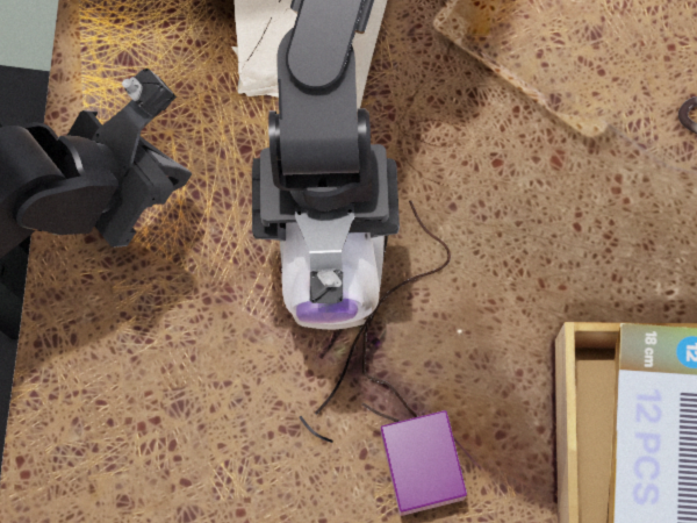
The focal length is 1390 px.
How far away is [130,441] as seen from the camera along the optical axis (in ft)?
4.357

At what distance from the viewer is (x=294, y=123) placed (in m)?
1.030

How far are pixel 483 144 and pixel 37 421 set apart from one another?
0.501m

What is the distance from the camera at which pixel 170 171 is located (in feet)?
3.921

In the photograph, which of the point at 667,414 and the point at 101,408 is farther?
the point at 101,408

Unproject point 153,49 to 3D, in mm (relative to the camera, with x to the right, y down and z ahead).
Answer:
(-194, -214, 1427)

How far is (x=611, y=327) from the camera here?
125.7cm

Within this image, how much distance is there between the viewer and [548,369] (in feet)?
4.371

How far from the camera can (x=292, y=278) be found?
1206mm

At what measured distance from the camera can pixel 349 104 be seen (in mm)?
1028

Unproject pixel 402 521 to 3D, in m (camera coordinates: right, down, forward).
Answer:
(0.051, 0.241, 1.301)

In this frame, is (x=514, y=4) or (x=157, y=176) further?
(x=514, y=4)

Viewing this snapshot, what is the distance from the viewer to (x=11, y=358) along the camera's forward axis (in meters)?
1.864

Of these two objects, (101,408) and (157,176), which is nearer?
(157,176)

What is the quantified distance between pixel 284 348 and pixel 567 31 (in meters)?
0.435

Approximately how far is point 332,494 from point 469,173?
0.341 meters

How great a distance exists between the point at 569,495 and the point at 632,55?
472 millimetres

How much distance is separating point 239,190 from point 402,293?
0.190m

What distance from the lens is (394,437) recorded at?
1274mm

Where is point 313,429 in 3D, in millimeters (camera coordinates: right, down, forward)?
(-33, 158, 1325)

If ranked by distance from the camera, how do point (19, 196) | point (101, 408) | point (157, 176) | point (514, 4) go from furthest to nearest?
point (514, 4) > point (101, 408) > point (157, 176) > point (19, 196)

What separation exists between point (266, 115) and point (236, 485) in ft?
1.197

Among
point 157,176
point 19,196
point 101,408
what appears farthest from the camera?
point 101,408
